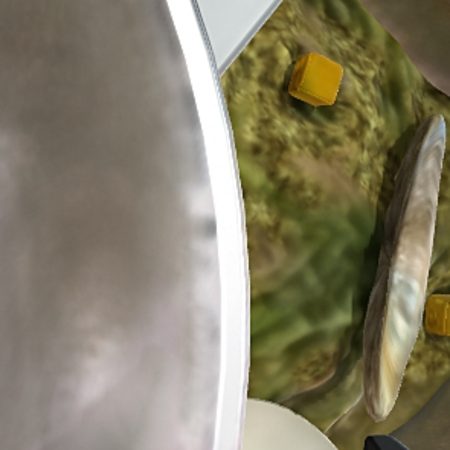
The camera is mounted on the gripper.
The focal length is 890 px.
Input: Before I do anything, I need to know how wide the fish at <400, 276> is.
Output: About 20 millimetres
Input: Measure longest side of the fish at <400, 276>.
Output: About 134 millimetres
